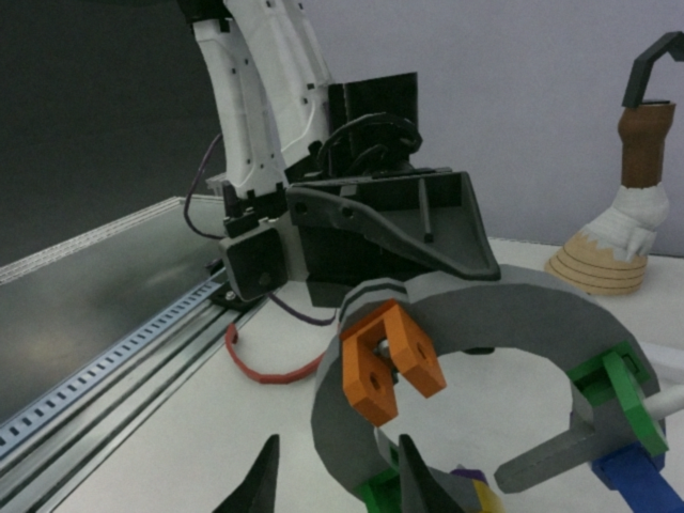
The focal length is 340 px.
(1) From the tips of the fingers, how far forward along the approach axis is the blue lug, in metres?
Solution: about 0.006m
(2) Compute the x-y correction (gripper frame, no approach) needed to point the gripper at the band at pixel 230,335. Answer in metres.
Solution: left by 0.132m, then down by 0.031m
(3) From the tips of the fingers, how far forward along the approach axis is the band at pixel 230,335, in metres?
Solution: about 0.273m
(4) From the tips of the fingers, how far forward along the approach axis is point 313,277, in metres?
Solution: about 0.091m
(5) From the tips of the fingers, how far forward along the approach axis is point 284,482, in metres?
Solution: about 0.133m
